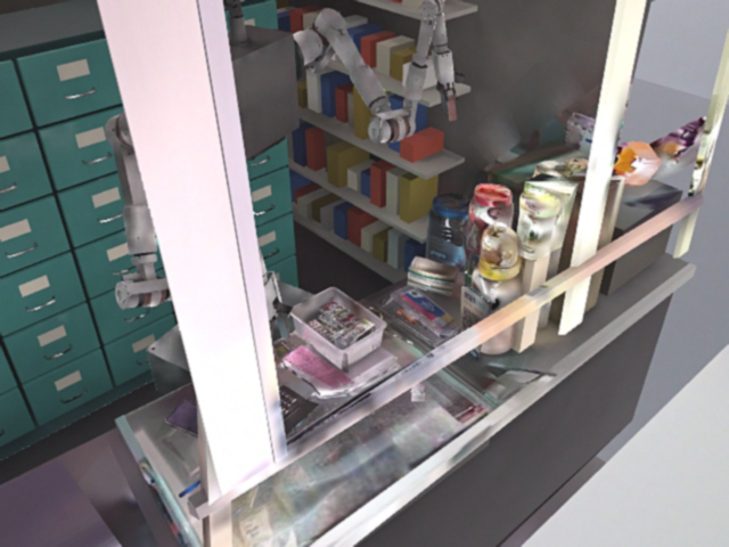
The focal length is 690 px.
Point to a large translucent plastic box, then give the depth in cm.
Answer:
(318, 341), 181.2 cm

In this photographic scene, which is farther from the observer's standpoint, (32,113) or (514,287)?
(32,113)

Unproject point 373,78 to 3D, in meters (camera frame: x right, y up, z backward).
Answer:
(0.025, 0.570, -2.026)

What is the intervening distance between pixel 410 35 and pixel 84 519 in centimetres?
212.6

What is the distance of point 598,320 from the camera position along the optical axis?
6.438 ft

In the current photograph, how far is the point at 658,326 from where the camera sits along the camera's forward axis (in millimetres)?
2333

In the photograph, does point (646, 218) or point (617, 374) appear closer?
point (646, 218)

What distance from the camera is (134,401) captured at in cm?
273.0

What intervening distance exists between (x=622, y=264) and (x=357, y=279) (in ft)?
5.121

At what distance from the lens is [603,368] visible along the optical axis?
7.034ft

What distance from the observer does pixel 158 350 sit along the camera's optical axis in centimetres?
238.7

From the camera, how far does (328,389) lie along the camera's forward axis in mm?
1738

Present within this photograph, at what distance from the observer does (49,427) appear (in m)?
2.578

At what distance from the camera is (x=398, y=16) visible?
2.708m

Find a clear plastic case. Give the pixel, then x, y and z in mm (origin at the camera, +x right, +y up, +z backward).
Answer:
[426,335], at (171, -171, -1915)

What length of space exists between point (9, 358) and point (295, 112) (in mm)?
1292

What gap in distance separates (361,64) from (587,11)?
2.324 ft

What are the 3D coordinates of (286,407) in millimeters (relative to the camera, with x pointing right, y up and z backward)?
(-189, -324, -1683)

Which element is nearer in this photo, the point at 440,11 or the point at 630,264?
the point at 440,11
